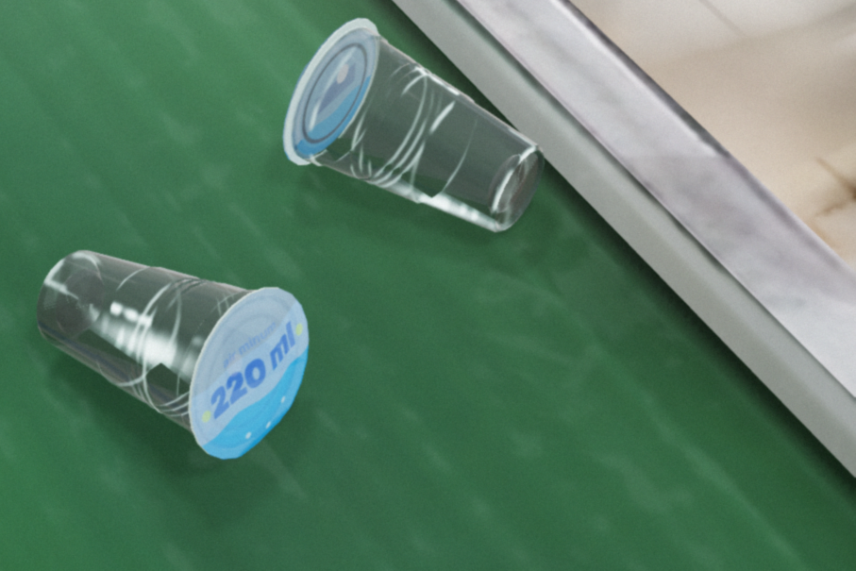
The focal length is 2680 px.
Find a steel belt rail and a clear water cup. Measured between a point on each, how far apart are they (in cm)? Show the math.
Steel belt rail: pixel (768, 283), depth ≈ 94.1 cm
Clear water cup: pixel (159, 334), depth ≈ 92.5 cm
Offset across the image ≈ 21.3 cm
Depth offset = 94.1 − 92.5 = 1.6 cm
Straight-line distance = √(offset across the image² + depth offset²) = √(21.3² + 1.6²) = 21.4 cm
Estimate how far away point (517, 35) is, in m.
1.051
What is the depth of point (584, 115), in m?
1.013
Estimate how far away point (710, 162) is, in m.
0.989
